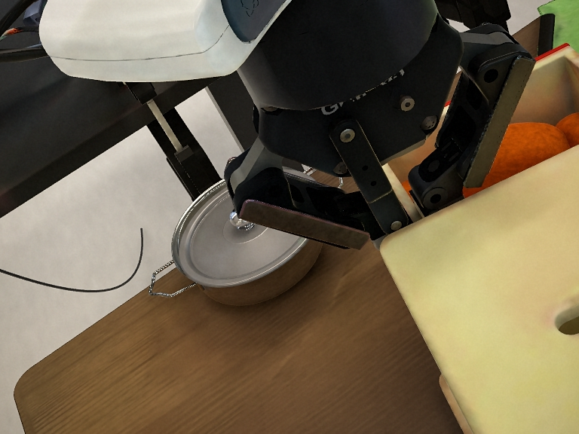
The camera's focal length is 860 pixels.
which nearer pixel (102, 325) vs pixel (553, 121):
Pixel (553, 121).
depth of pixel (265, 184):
33.2 cm.
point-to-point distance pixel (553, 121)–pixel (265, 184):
19.4 cm.
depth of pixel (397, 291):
49.6 cm.
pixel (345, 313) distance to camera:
50.0 cm.
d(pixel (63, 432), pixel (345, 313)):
18.6 cm.
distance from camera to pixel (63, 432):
51.9 cm.
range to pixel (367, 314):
49.3 cm.
